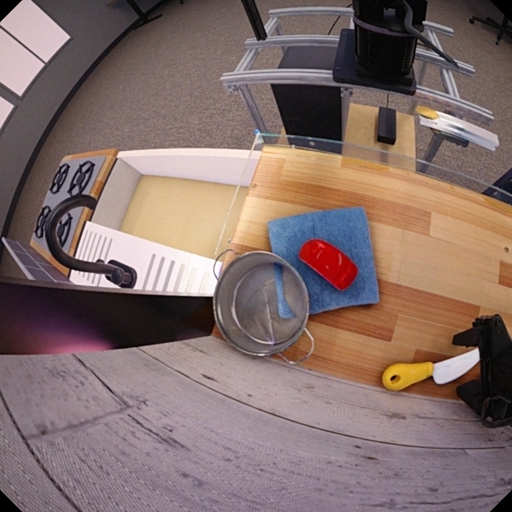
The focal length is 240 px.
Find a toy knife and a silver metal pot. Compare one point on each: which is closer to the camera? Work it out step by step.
Toy knife: at (449, 369), depth ≈ 16.9 cm
Silver metal pot: at (245, 276), depth ≈ 25.8 cm
Compare the depths: 16.9 < 25.8
Closer to the camera: toy knife
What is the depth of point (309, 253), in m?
0.217
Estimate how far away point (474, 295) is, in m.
0.181
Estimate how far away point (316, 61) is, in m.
0.418
